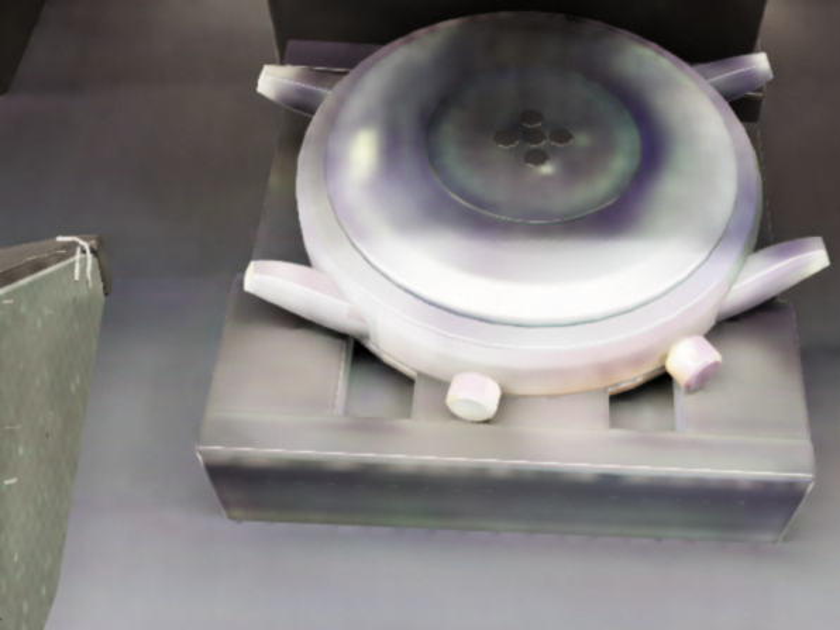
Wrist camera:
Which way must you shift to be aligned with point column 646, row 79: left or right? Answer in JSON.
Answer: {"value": "right"}
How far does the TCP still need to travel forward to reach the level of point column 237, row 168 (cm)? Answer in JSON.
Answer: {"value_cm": 4.4}
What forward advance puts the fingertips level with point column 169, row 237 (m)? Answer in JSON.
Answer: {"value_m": 0.034}
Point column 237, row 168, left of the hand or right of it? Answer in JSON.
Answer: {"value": "left"}
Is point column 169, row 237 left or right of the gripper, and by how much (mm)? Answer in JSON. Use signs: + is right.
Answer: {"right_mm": -44}
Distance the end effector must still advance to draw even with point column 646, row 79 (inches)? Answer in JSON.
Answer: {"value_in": 0.9}
